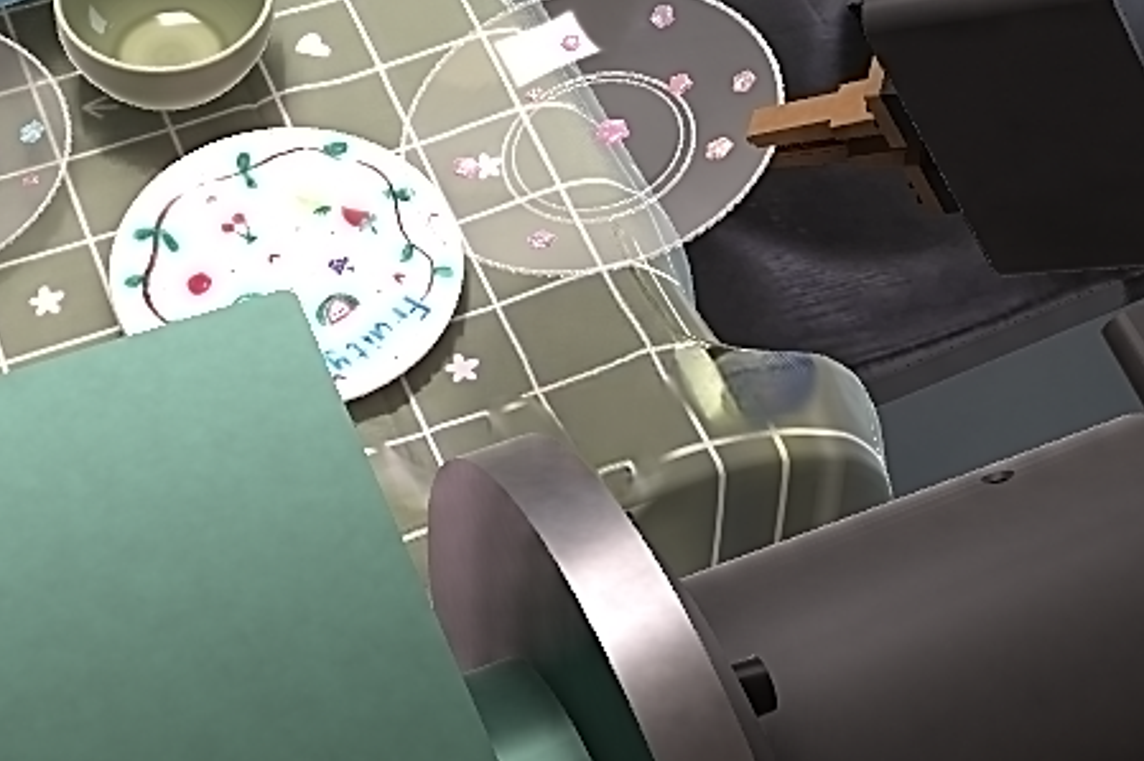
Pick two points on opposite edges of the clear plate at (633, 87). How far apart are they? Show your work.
True size ≈ 14.7 cm
Edge pixels: (405, 190), (779, 66)
Size in the image = √((779 - 405)² + (190 - 66)²) = 394 px
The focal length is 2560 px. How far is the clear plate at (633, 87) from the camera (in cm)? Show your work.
Distance = focal length × true size / size in the image = 2560 × 14.7 / 394 = 95.5 cm
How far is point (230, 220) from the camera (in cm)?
106.4
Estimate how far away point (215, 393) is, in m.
0.425
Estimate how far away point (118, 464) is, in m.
0.415
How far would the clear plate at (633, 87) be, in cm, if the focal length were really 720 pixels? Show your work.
Distance = focal length × true size / size in the image = 720 × 14.7 / 394 = 26.9 cm
